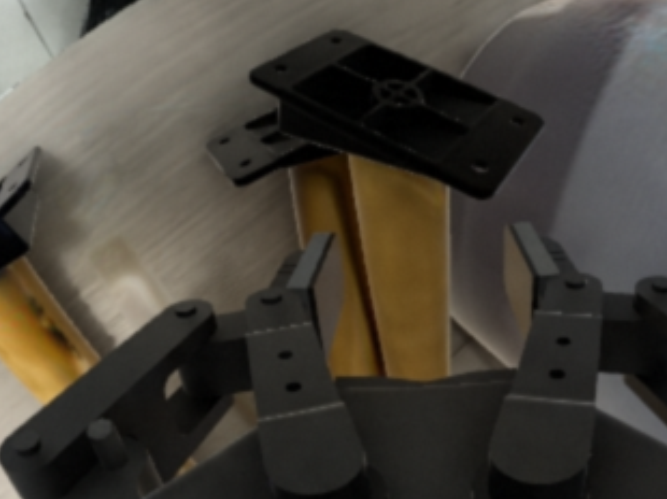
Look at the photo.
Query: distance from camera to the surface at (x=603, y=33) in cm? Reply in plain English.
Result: 17.7 centimetres or so.
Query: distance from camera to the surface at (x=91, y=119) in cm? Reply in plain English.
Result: 18.5 centimetres or so.
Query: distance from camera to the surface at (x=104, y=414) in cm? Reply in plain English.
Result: 8.3 centimetres or so.
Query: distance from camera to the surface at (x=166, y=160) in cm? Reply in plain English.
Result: 20.3 centimetres or so.
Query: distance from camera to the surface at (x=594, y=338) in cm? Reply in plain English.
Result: 7.8 centimetres or so.
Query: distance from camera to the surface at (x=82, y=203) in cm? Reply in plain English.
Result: 19.6 centimetres or so.
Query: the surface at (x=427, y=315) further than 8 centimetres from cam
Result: yes
